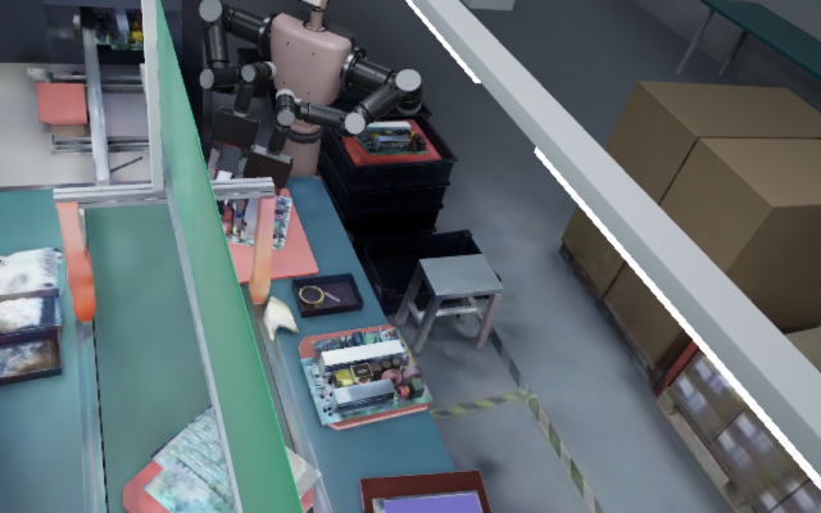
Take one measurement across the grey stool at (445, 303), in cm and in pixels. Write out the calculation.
Real span ≈ 47.1 cm
Endpoints: (400, 307), (500, 299)
Apparent span = √((500 − 400)² + (307 − 299)²) = 100 px
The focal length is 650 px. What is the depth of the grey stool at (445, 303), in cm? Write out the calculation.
Distance = focal length × real span / apparent span = 650 × 47.1 / 100 = 306.1 cm
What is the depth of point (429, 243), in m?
3.478
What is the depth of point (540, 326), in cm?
330.0
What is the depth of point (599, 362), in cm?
320.4
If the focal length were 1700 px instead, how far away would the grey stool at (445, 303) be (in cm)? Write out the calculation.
Distance = focal length × real span / apparent span = 1700 × 47.1 / 100 = 800.7 cm
